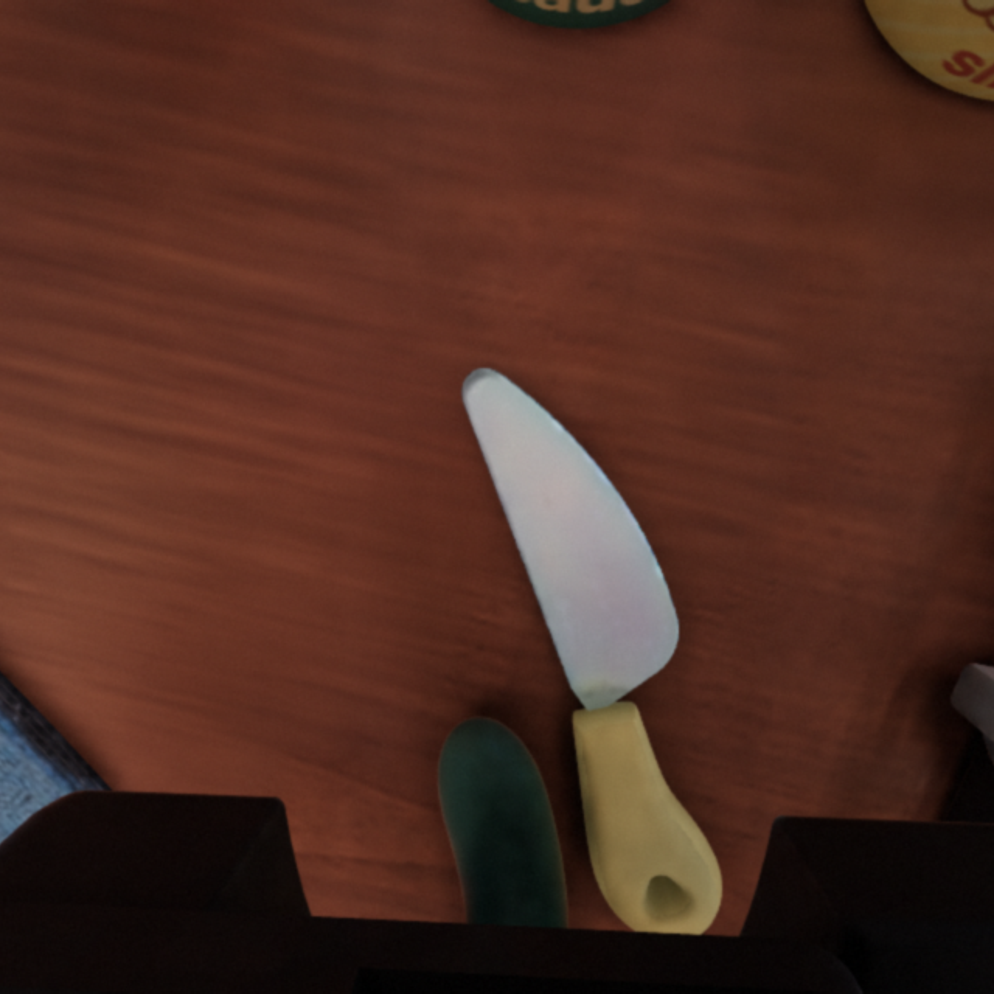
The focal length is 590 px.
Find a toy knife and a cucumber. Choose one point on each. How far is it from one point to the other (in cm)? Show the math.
Toy knife: pixel (653, 872), depth ≈ 12.5 cm
Cucumber: pixel (522, 882), depth ≈ 11.7 cm
Gap in the image plane ≈ 2.8 cm
Depth gap = 12.5 − 11.7 = 0.8 cm
Distance = √(gap in the image plane² + depth gap²) = √(2.8² + 0.8²) = 2.9 cm
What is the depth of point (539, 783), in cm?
12.3
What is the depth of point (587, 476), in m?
0.119
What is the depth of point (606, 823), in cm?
12.5
